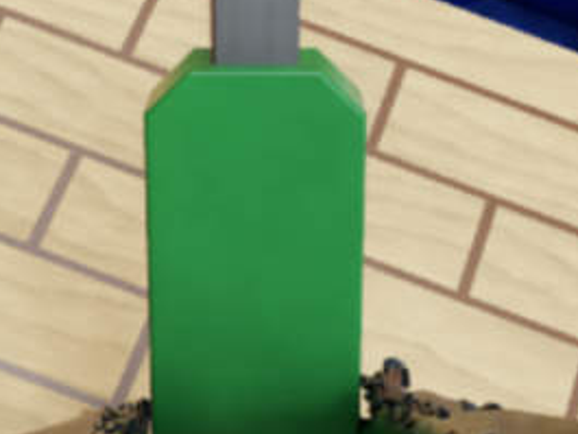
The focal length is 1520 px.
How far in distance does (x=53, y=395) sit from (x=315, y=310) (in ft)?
0.280

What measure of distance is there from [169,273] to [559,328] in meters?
0.101

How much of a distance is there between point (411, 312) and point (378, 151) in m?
0.021

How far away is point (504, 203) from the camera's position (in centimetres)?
18.4

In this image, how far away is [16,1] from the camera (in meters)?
0.186

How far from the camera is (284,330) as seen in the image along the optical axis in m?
0.085

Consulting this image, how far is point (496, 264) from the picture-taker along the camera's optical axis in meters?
0.180

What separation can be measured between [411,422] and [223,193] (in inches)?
0.91

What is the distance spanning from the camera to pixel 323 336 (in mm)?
85

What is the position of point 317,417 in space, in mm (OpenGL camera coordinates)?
(2, -11, -87)

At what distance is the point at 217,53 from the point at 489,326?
0.101m

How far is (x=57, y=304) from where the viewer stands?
16.9 cm

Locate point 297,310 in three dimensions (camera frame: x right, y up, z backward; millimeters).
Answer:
(0, -5, -85)

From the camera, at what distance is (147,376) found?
0.167 m

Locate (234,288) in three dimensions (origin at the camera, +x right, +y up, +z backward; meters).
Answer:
(-0.003, -0.004, -0.084)

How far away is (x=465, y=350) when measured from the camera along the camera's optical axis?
174mm

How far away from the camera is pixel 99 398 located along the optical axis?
0.542 ft
